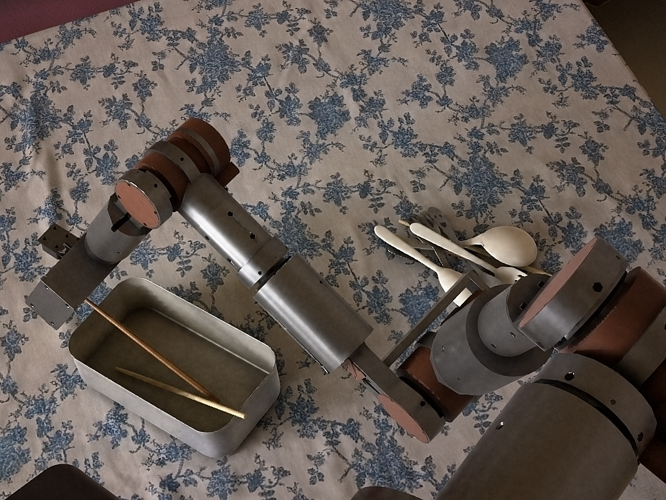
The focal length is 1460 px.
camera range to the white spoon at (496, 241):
1.66 m
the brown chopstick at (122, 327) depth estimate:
1.56 m
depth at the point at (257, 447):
1.55 m
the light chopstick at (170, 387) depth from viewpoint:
1.57 m
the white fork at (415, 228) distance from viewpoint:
1.68 m
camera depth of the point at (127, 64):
1.92 m
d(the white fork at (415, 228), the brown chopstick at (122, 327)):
0.36 m
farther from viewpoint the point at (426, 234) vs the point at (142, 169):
the point at (426, 234)
